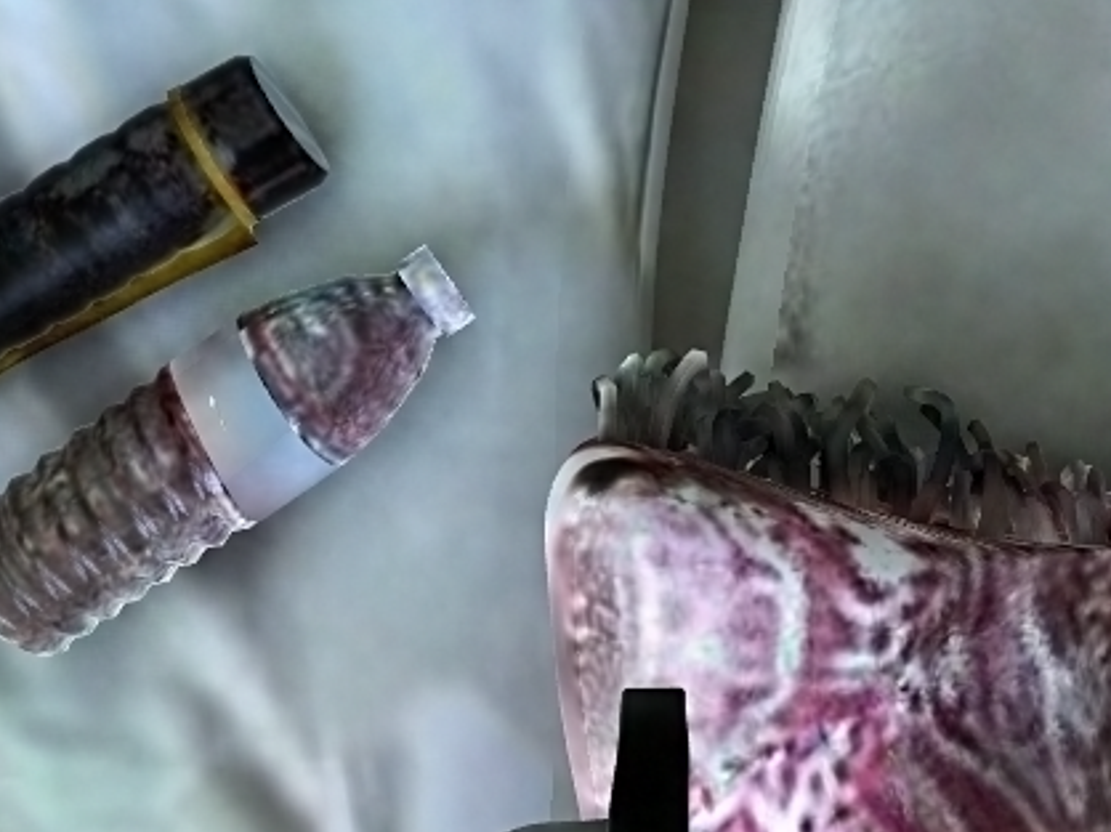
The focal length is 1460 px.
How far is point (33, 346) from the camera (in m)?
0.52
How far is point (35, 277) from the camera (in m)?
0.48
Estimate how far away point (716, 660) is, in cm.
35.6
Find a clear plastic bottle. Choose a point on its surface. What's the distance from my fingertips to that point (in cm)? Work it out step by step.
Where the fingertips would meet: at (922, 766), depth ≈ 17.1 cm
Clear plastic bottle: at (35, 578), depth ≈ 48.4 cm
Forward = object depth − fingertip depth = 48.4 − 17.1 = 31.3 cm
Right of the fingertips ≈ -24.0 cm
Down from the fingertips ≈ -2.1 cm
Straight-line distance = √(forward² + right² + down²) = √(31.3² + (-24.0)² + (-2.1)²) = 39.5 cm
